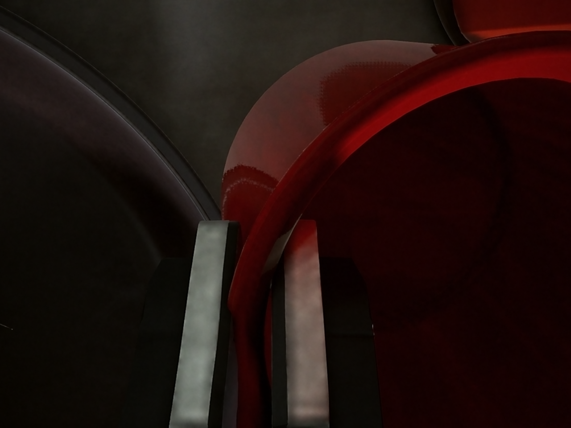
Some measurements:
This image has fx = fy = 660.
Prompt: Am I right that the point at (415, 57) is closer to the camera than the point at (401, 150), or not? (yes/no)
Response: Yes.

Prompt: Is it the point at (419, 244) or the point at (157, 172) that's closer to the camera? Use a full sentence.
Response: Measured from the camera, the closer of the point at (419, 244) and the point at (157, 172) is the point at (419, 244).

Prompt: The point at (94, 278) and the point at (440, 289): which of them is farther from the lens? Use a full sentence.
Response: Of the point at (94, 278) and the point at (440, 289), the one farther from the camera is the point at (94, 278).

